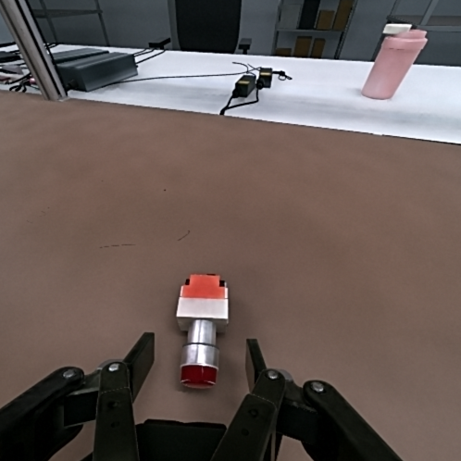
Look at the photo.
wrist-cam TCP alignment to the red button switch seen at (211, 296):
1cm right, 3cm up.
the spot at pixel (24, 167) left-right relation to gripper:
Left.
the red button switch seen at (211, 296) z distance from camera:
17cm.
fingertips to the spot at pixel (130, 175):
28cm.
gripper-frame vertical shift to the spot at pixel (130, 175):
17cm up.
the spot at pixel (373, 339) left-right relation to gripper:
Right.
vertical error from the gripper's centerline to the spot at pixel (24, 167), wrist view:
19cm up.
